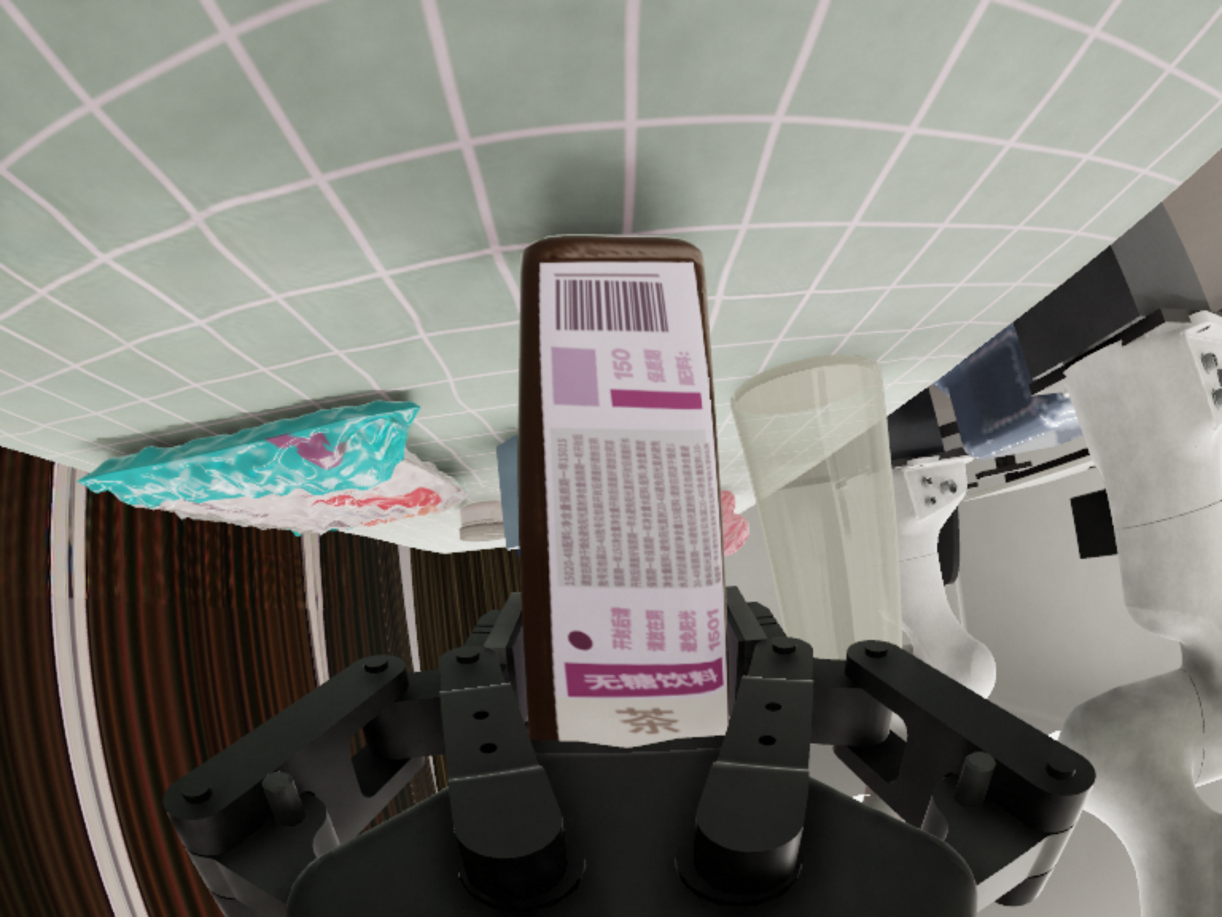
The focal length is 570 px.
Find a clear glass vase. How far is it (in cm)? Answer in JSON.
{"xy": [817, 414], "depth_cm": 28.9}
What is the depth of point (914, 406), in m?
0.778
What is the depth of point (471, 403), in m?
0.302
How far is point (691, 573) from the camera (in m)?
0.120
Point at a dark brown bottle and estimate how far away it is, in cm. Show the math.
Pixel: (659, 510)
Opposite edges: (517, 494), (720, 485)
Size in the image = √((720 - 517)² + (494 - 485)²) = 203 px
Physical size ≈ 4.6 cm
Depth = focal length × physical size / size in the image = 570 × 4.6 / 203 = 12.9 cm
